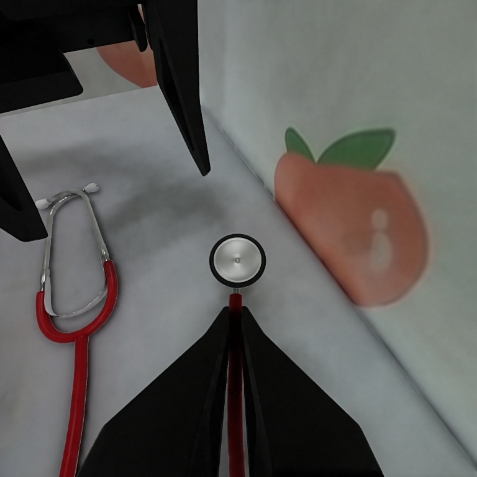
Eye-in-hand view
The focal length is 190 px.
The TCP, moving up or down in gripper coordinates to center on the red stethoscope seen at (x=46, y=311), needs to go 4 cm down.
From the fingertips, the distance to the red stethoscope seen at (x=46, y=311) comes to 18 cm.
